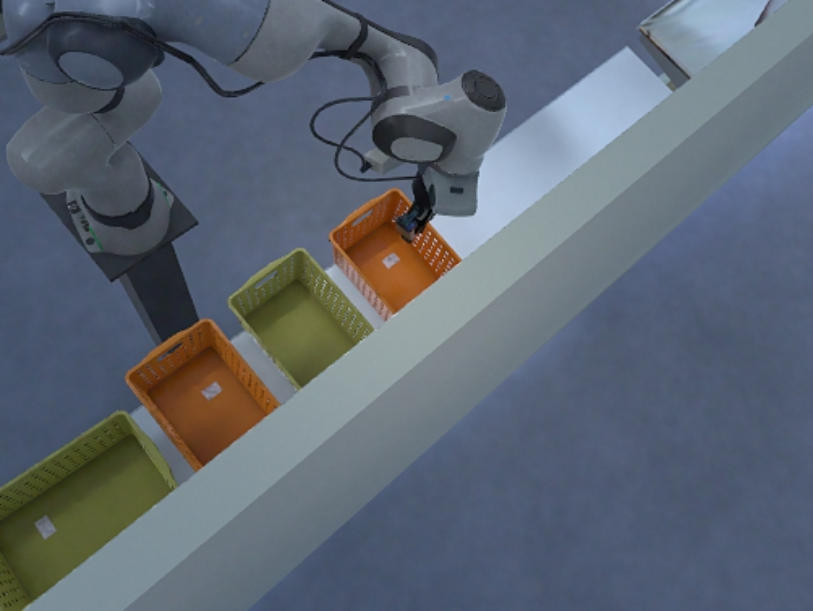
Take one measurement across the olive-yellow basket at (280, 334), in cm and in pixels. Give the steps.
Actual size ≈ 17.0 cm
Opposite edges: (259, 348), (335, 285)
Apparent size = sqrt((335 - 259)^2 + (348 - 285)^2) = 99 px
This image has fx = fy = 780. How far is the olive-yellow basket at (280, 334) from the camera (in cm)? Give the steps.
Distance from the camera = focal length * actual size / apparent size = 780 * 17.0 / 99 = 133.9 cm
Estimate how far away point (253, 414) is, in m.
1.362
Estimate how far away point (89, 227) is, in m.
1.377
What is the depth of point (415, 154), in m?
1.056
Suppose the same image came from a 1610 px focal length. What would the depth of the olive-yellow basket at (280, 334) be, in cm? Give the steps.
Distance from the camera = focal length * actual size / apparent size = 1610 * 17.0 / 99 = 276.5 cm
